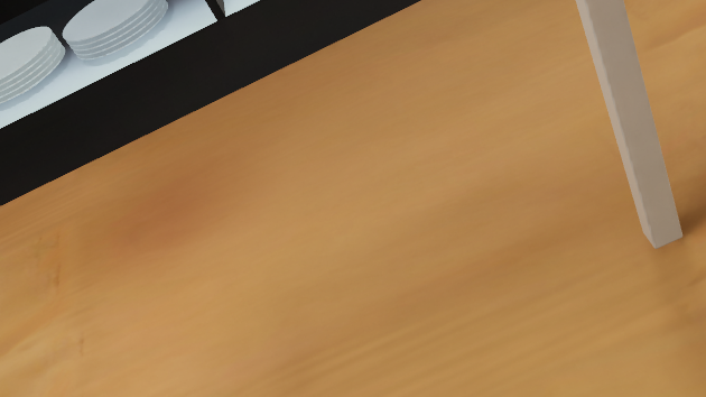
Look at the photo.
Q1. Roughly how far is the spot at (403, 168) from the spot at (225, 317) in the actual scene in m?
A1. approximately 0.39 m

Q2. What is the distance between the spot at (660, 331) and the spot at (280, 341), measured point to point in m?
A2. approximately 0.55 m

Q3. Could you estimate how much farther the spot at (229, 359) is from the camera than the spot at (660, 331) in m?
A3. approximately 0.30 m

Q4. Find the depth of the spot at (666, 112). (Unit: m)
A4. approximately 1.30 m

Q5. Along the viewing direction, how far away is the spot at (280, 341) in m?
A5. approximately 1.28 m

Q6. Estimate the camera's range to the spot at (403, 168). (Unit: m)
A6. approximately 1.48 m

